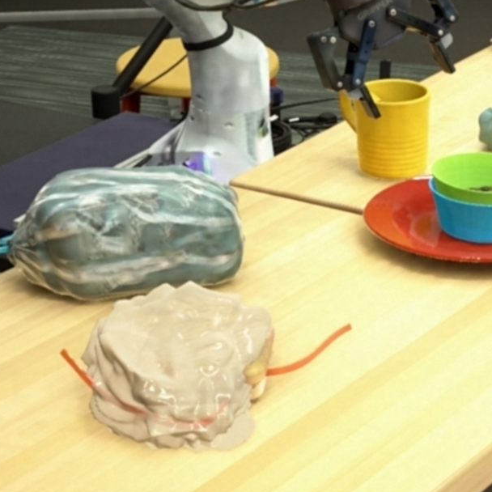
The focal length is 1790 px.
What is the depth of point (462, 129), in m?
2.233
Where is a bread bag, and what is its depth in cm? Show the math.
Location: (145, 226)
Edges: (1, 246), (239, 214)
Size in pixels = sqrt((239 - 1)^2 + (246 - 214)^2) = 240 px
Physical size ≈ 24.0 cm
Depth = focal length * physical size / size in pixels = 1790 * 24.0 / 240 = 179.0 cm
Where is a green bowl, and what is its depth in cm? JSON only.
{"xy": [449, 178], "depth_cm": 191.0}
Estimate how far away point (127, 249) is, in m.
1.723
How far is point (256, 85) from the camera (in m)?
2.471
